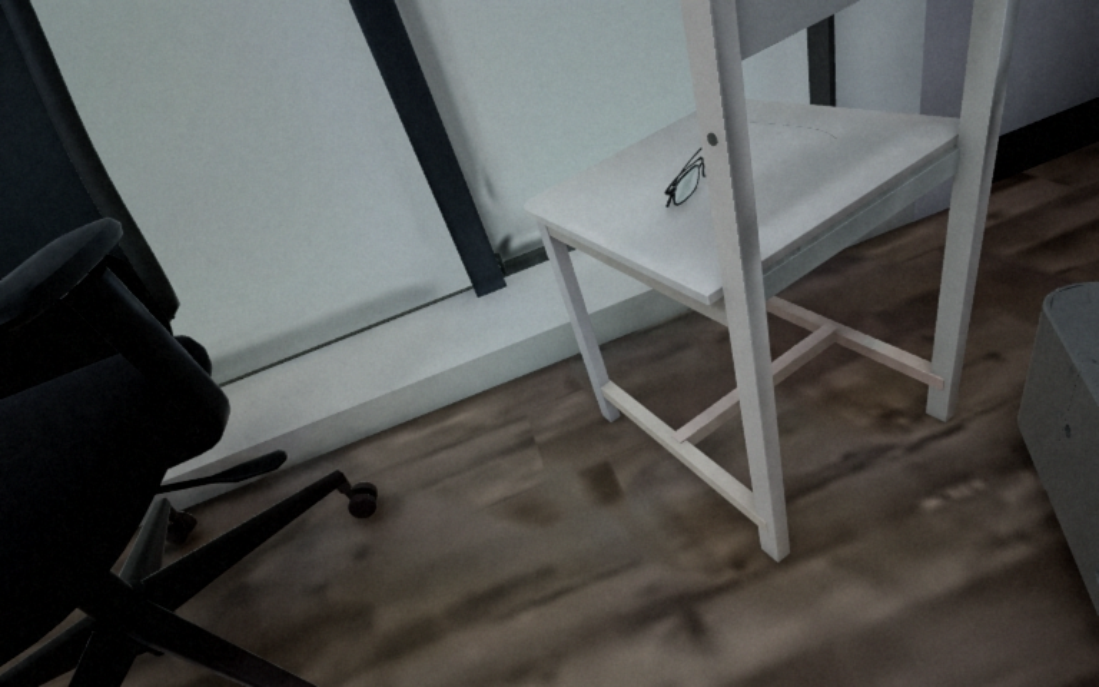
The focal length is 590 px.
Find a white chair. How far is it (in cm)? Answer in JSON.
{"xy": [737, 235], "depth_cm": 48.6}
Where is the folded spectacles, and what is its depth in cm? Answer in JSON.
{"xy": [691, 182], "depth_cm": 70.1}
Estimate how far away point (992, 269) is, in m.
1.099
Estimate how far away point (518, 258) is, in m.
1.478
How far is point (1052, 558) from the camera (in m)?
0.679
